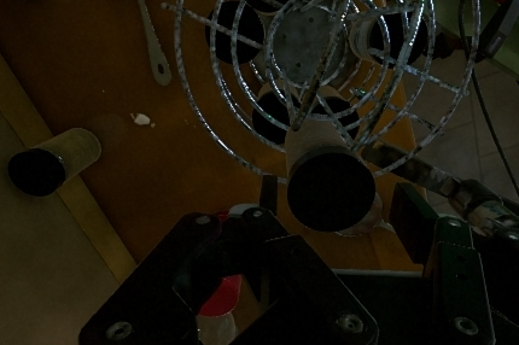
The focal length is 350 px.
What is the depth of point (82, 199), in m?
0.408
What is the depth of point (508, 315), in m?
0.119
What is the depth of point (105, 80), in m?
0.374
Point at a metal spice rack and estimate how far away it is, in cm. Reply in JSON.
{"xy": [303, 52], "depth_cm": 35.6}
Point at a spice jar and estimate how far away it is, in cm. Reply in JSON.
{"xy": [68, 147], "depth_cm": 34.9}
